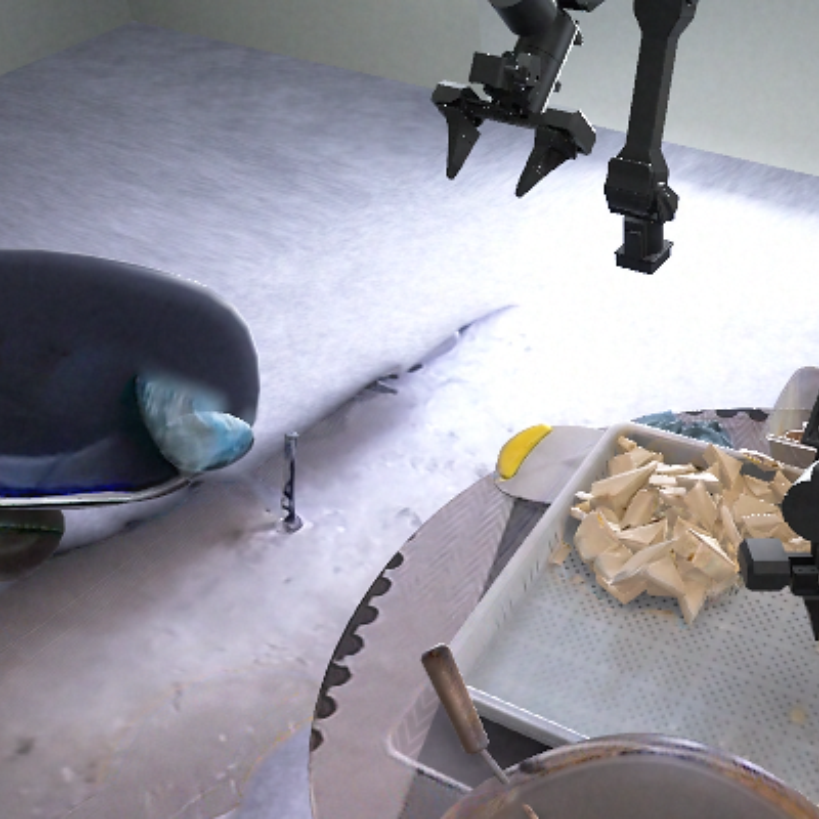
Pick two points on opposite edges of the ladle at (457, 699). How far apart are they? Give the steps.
True size ≈ 11.8 cm
Endpoints: (432, 647), (491, 771)
Apparent size = √((491 − 432)² + (771 − 647)²) = 137 px
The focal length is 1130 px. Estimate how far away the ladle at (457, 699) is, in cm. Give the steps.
Depth = focal length × true size ÷ apparent size = 1130 × 11.8 ÷ 137 = 97.3 cm
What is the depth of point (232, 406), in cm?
217.8
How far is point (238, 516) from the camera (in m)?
2.41
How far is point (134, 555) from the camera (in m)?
2.34
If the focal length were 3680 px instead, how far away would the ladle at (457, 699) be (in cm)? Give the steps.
Depth = focal length × true size ÷ apparent size = 3680 × 11.8 ÷ 137 = 317.0 cm
